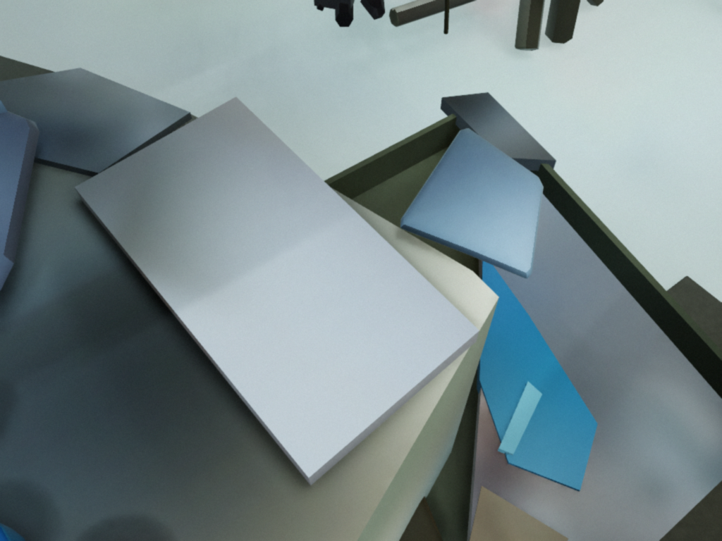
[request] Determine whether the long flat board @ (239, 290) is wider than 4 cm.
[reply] yes
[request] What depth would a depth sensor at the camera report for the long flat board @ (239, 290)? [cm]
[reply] approx. 22.5 cm
